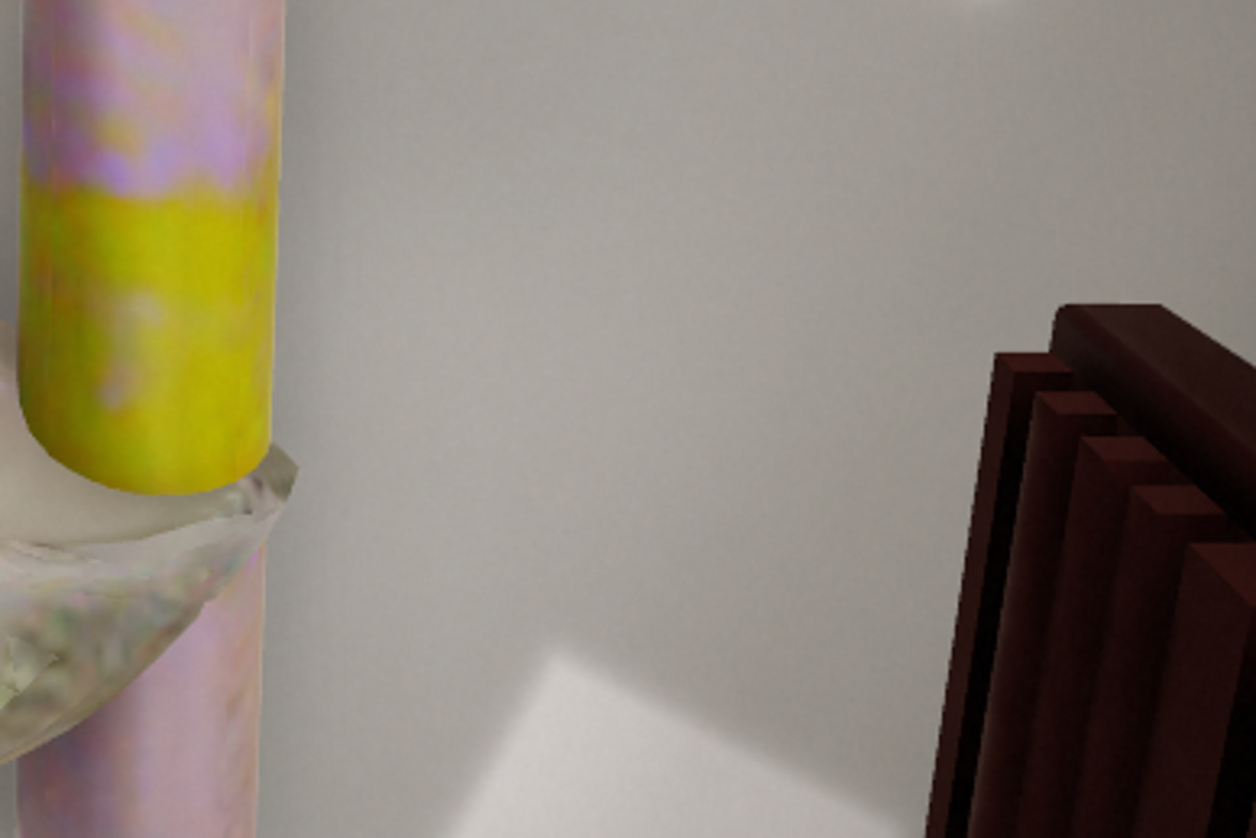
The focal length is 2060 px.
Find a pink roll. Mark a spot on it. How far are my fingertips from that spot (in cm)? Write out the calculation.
Where the fingertips would meet: at (252, 588), depth: about 7.7 cm
Pink roll: at (127, 88), depth: about 23.3 cm
Ahead = object depth - fingertip depth = 23.3 - 7.7 = 15.6 cm
Right of the fingertips: about -2.0 cm
Down from the fingertips: about -4.4 cm
Distance = sqrt(ahead^2 + right^2 + down^2) = sqrt(15.6^2 + (-2.0)^2 + (-4.4)^2) = 16.3 cm
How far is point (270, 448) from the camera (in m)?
0.255
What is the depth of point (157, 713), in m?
0.248
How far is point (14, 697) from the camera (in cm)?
23.8
